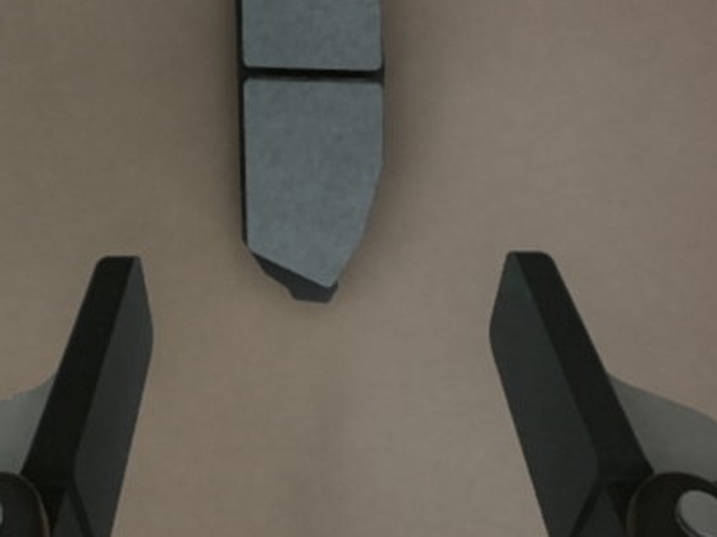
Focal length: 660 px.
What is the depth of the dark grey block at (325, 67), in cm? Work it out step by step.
Actual span ≈ 3.8 cm
Endpoints: (236, 70), (384, 66)
Span in pixels = √((384 - 236)² + (70 - 66)²) = 148 px
Distance = focal length × actual span / span in pixels = 660 × 3.8 / 148 = 16.9 cm
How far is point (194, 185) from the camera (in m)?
0.179
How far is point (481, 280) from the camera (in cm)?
18.3
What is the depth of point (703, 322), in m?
0.184
